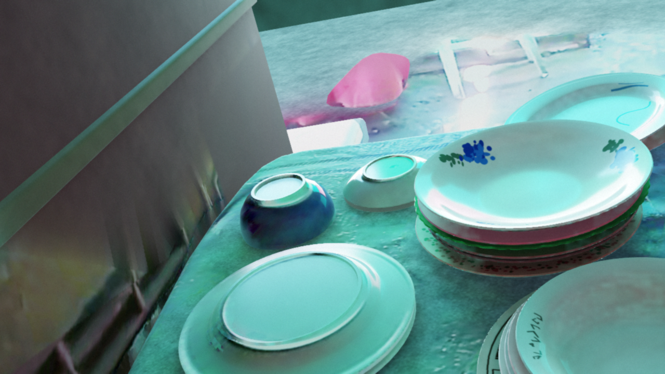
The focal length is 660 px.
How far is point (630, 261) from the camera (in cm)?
55.2
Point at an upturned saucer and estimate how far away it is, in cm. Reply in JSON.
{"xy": [396, 189], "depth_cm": 84.5}
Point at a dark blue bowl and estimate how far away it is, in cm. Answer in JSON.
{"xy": [275, 219], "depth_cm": 81.4}
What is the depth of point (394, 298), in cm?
65.1
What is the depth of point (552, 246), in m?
0.630
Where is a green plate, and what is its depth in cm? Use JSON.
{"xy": [630, 211], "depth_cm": 61.8}
